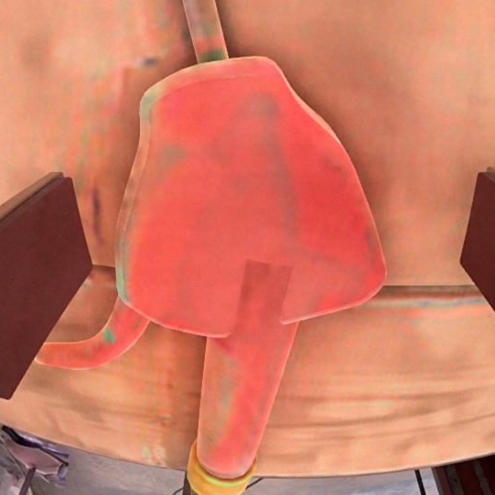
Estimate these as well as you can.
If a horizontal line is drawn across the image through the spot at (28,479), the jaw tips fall above it.
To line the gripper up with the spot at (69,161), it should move 6 cm left and 1 cm up.
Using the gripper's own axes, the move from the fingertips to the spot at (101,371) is 7 cm left, 7 cm down and 2 cm forward.
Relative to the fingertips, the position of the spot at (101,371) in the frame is lower.
